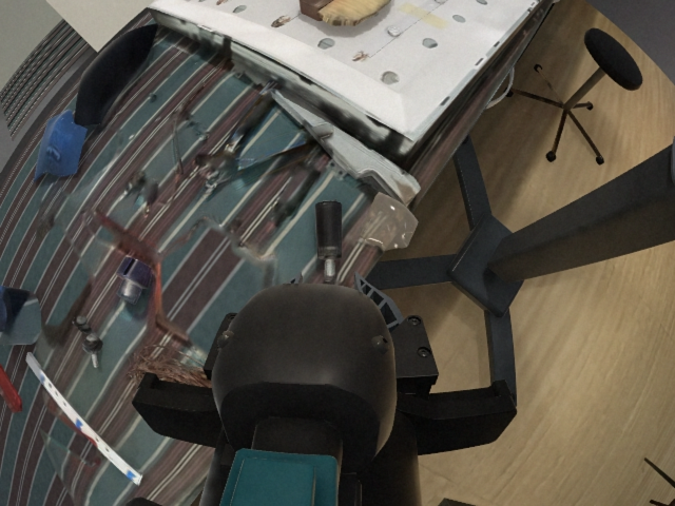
Operator: What's the depth to the blue bent sheet at x=51, y=155? Answer in cm.
Robot: 25.0cm.
Operator: distance camera the translucent beige scrap at x=379, y=229
Answer in cm.
Robot: It's roughly 23.4cm from the lens.
Operator: The black curved sheet at x=134, y=46 closer than the black stool at x=618, y=56? (Y/N)
Robot: Y
Operator: Any idea how far the black curved sheet at x=134, y=46 is from the translucent beige scrap at x=379, y=229? Answer in cm.
Robot: approx 36.1cm
